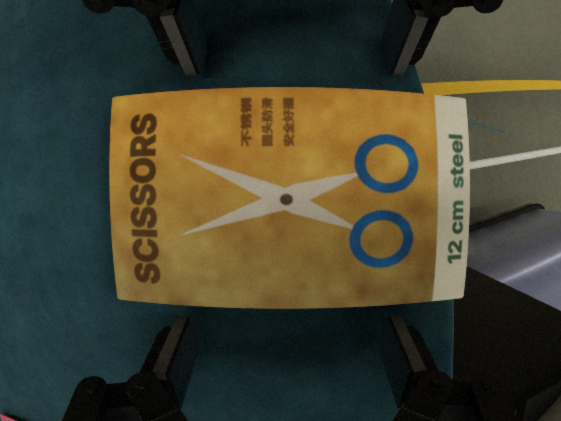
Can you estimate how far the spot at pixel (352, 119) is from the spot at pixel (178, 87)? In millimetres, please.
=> roughly 81mm
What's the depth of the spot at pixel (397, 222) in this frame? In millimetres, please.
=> Estimated at 125mm.
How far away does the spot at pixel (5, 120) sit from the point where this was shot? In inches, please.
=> Its depth is about 5.6in.
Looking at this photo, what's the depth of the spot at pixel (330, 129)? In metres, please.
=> Its depth is about 0.122m.
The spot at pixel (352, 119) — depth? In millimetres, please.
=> Somewhere near 122mm.
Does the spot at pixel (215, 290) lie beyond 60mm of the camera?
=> Yes.
